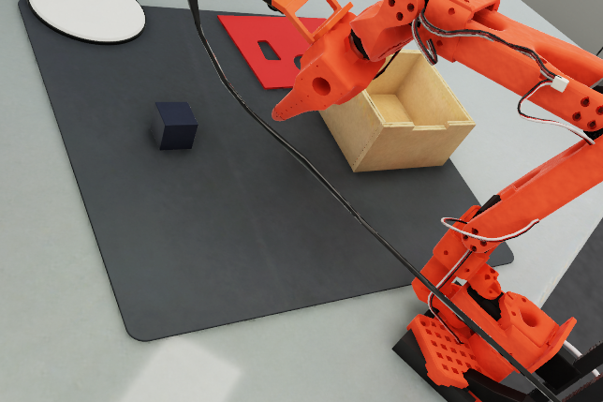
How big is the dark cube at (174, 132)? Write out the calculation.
Actual span ≈ 4.1 cm
Opposite edges: (174, 102), (174, 149)
Span in the image = 149 - 102 = 47 px
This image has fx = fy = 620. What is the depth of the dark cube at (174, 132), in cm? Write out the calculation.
Distance from the camera = focal length * actual span / span in the image = 620 * 4.1 / 47 = 54.1 cm
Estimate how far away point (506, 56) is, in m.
0.370
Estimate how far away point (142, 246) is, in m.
0.477
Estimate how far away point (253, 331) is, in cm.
47.6
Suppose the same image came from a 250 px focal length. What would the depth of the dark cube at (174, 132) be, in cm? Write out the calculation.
Distance from the camera = focal length * actual span / span in the image = 250 * 4.1 / 47 = 21.8 cm
